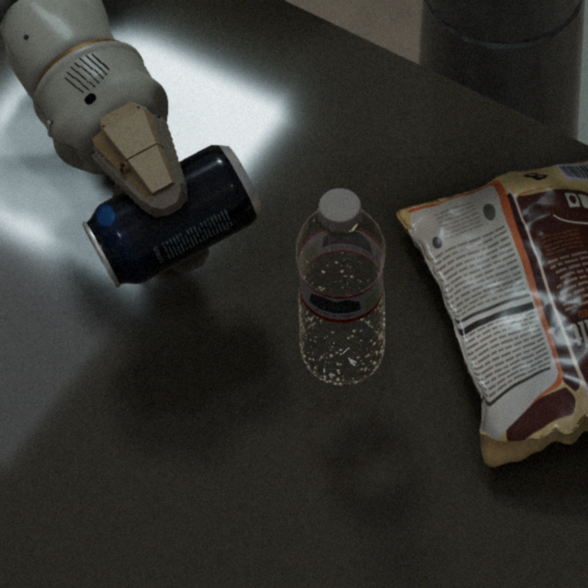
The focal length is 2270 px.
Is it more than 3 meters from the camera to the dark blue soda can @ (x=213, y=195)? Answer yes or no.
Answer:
no
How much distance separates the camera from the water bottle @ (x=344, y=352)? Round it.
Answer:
1.7 meters
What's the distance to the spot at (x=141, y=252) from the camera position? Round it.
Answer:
1.6 meters
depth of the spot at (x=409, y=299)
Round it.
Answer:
1.7 meters
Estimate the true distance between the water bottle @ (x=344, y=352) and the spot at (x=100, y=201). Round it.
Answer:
0.3 meters
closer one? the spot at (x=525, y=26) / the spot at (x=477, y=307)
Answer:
the spot at (x=477, y=307)
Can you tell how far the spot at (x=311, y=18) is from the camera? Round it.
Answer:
1.9 meters
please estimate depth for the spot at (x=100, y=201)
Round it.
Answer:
1.8 meters
